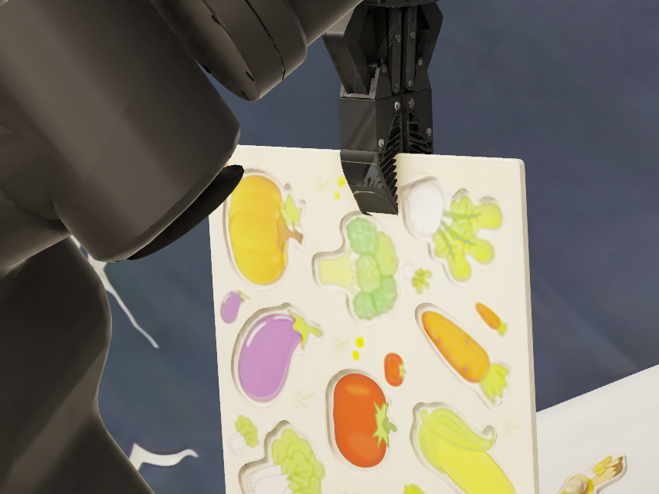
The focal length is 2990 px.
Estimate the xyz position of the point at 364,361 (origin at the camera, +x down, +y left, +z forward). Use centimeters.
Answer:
(6.5, -2.0, 169.9)

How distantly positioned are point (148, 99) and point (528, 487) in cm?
49.5

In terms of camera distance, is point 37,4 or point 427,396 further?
point 427,396

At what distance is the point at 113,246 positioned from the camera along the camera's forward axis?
1.246 m

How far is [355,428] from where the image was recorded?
1715 mm

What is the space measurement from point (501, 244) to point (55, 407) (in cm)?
37.5

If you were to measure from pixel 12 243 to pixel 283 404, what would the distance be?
1.601 ft

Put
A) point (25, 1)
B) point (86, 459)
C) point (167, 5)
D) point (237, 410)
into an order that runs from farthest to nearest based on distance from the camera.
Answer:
point (237, 410) > point (86, 459) > point (167, 5) > point (25, 1)

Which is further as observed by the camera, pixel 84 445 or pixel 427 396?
pixel 427 396

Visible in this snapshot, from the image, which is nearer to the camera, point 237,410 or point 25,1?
point 25,1

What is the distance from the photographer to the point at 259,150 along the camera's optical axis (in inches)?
67.74

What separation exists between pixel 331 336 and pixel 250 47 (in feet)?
1.621

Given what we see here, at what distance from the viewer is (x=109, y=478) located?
4.548ft

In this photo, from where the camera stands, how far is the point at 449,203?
164.7cm

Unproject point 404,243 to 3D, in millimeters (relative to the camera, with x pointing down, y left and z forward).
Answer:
(-2, -42, 1667)

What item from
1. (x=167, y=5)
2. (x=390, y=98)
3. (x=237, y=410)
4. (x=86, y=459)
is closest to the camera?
(x=167, y=5)

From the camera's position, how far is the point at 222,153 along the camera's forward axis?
1.243m

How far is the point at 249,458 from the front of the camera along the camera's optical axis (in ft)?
5.791

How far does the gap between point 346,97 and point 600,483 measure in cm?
37.3

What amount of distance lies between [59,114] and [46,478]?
0.666 ft

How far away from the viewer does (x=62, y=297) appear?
4.413ft

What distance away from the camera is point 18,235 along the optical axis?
1268mm

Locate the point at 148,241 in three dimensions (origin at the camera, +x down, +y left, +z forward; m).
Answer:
(-0.002, 0.075, 1.246)
